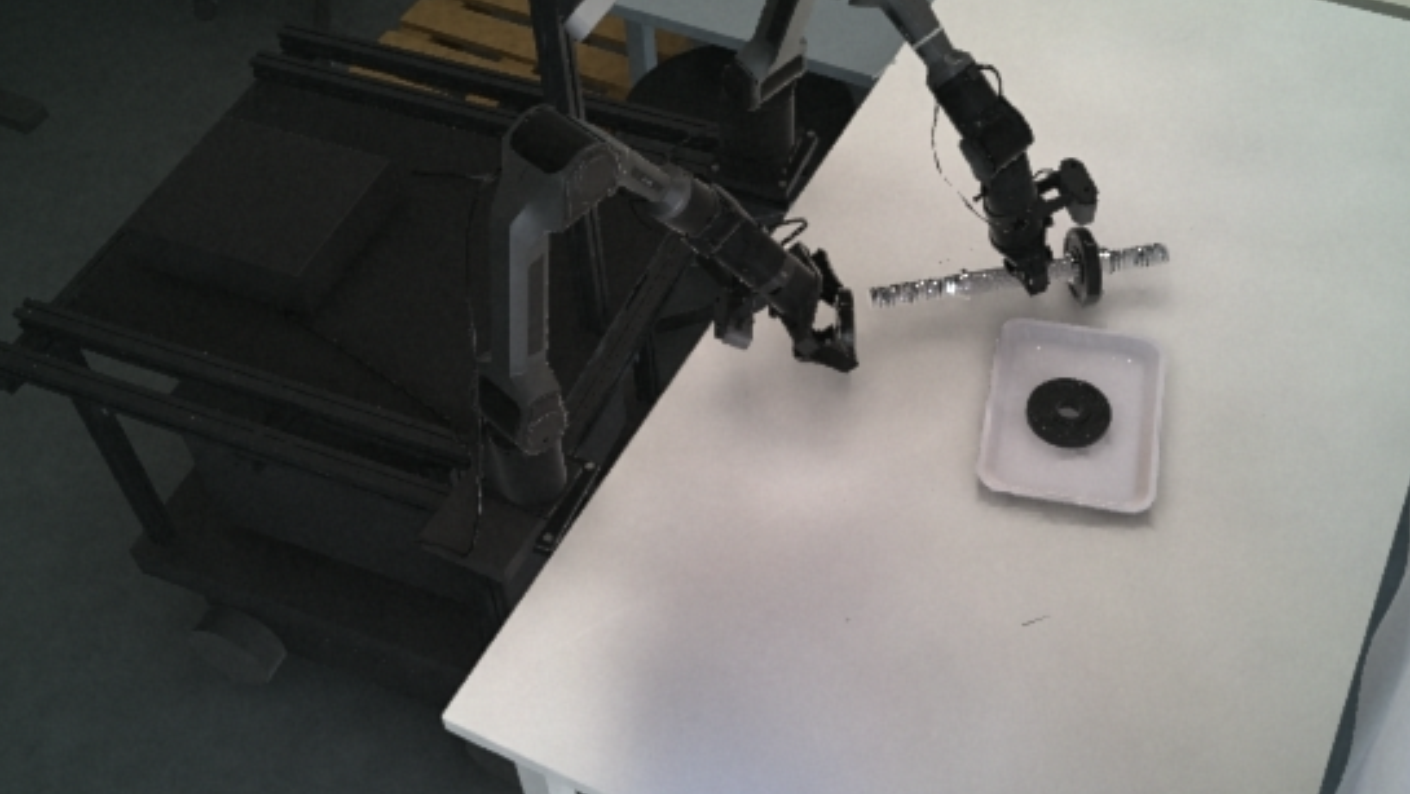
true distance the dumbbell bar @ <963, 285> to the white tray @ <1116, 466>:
0.28 m
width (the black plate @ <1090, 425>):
0.09 m
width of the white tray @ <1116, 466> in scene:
0.19 m
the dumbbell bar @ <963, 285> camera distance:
1.81 m
